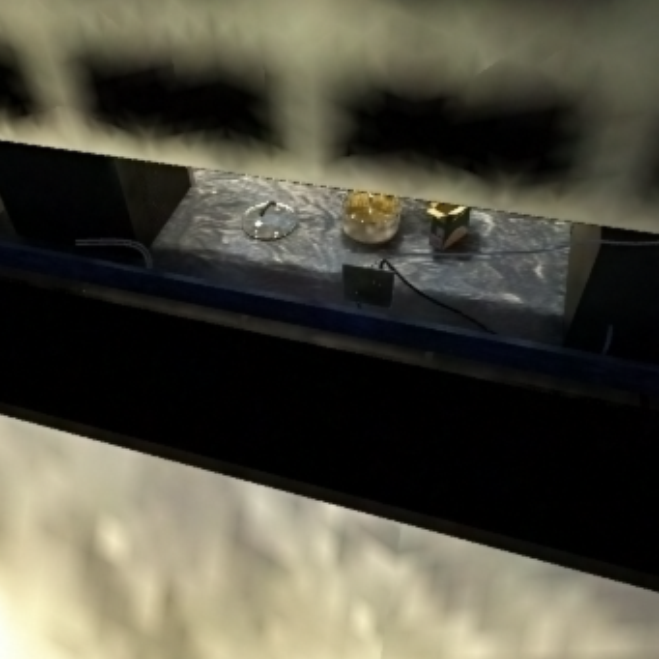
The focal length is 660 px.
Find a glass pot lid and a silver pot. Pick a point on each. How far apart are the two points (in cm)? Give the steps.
Glass pot lid: at (267, 227), depth ≈ 191.7 cm
Silver pot: at (377, 230), depth ≈ 181.5 cm
Difference in the image plane ≈ 30.3 cm
Depth difference = 191.7 − 181.5 = 10.2 cm
Total distance = √(difference in the image plane² + depth difference²) = √(30.3² + 10.2²) = 32.0 cm
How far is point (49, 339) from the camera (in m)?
2.08
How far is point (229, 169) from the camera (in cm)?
136.5
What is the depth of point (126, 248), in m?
1.87
